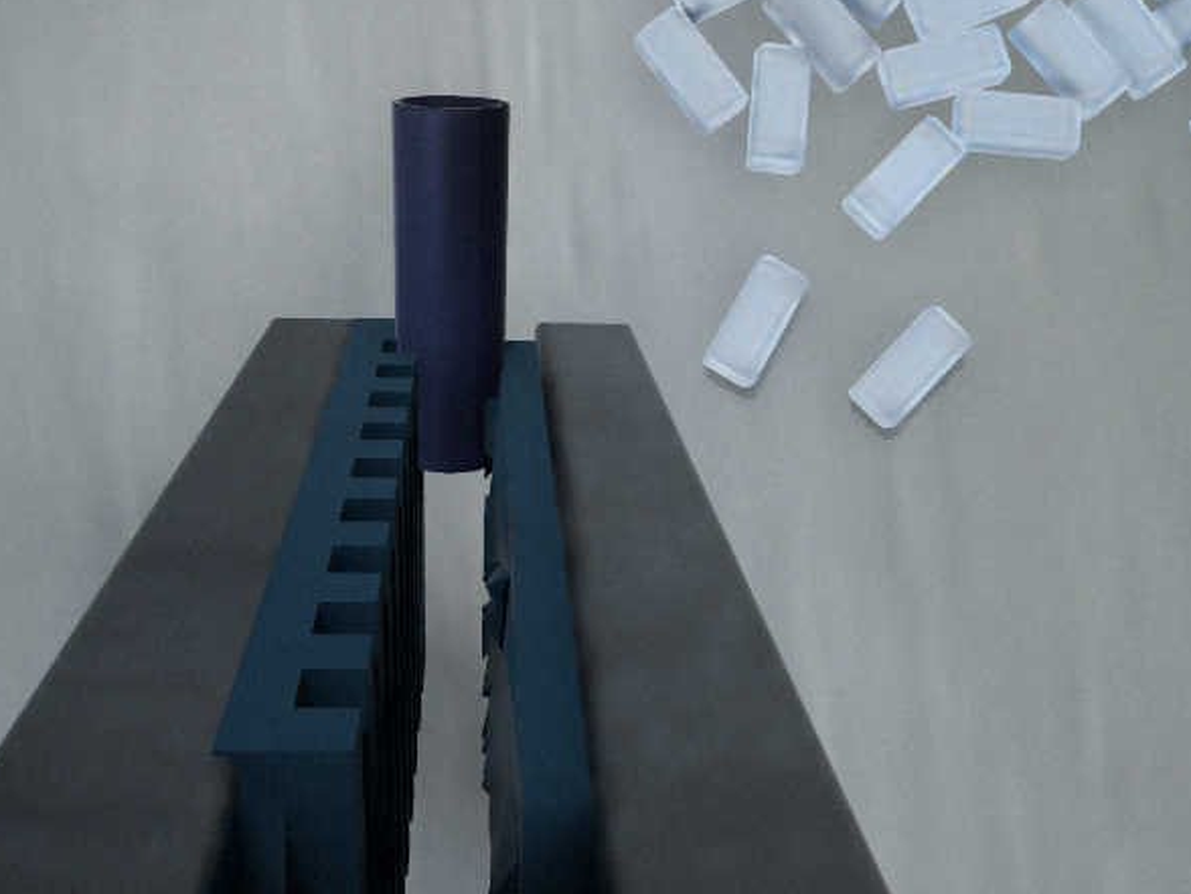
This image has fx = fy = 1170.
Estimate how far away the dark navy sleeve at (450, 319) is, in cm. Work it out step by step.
Actual size ≈ 2.1 cm
Endpoints: (450, 95), (450, 473)
Size in pixels = 473 - 95 = 378 px
Distance from the camera = focal length · actual size / size in pixels = 1170 · 2.1 / 378 = 6.5 cm
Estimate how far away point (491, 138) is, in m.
0.060
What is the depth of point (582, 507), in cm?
4.8
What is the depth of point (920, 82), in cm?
12.0
